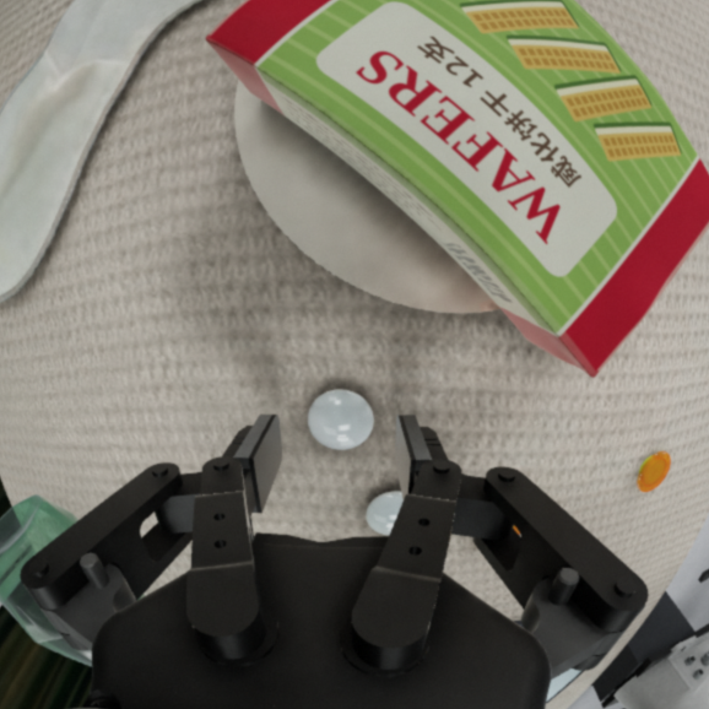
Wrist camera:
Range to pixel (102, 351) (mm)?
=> 161
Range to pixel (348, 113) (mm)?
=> 80
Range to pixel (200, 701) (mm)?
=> 34
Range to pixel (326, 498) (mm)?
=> 180
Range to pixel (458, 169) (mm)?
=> 84
